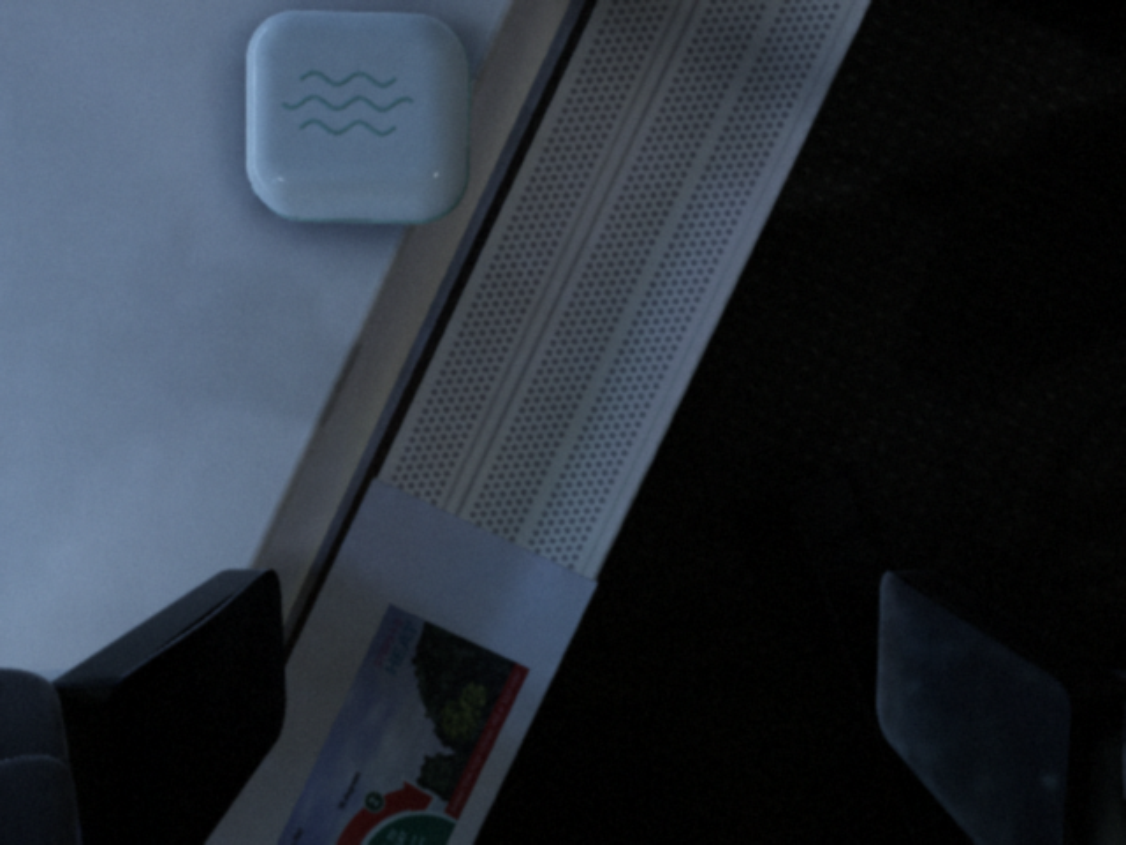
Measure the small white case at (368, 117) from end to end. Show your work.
True size ≈ 5.2 cm
Edge pixels: (246, 117), (469, 117)
Size in pixels = 469 - 246 = 223 px
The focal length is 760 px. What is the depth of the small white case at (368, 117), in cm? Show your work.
Distance from the camera = focal length * true size / size in pixels = 760 * 5.2 / 223 = 17.7 cm
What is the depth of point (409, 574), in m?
0.369
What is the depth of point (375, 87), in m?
0.175
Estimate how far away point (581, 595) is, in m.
0.369
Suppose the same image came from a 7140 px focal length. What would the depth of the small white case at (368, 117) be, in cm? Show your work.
Distance from the camera = focal length * true size / size in pixels = 7140 * 5.2 / 223 = 166.5 cm
